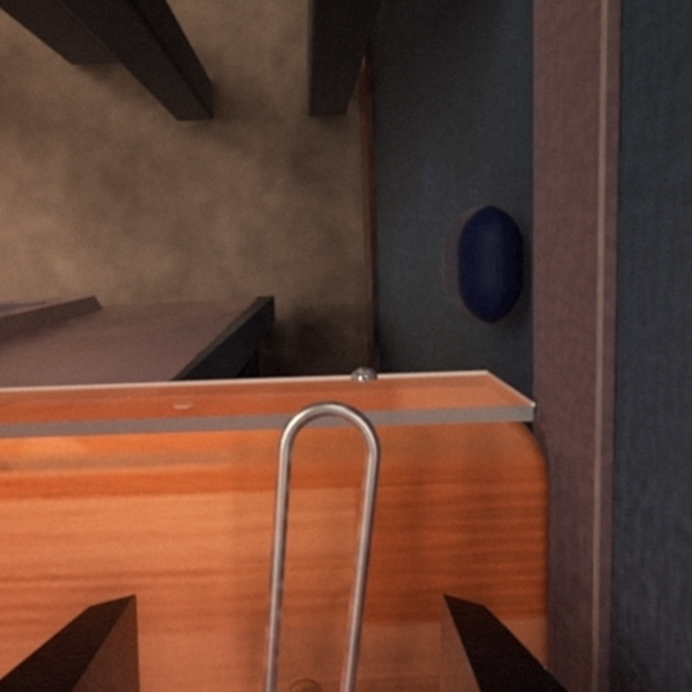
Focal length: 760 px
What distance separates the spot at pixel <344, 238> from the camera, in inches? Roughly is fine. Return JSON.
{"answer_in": 24}
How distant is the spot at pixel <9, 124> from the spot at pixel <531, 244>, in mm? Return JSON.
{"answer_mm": 529}
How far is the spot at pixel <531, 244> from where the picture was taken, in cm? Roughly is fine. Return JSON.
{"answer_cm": 18}
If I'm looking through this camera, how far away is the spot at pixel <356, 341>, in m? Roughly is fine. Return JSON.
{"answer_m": 0.63}
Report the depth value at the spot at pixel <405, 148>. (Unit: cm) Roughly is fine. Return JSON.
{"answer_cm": 39}
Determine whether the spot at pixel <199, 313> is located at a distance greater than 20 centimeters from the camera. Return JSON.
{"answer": true}
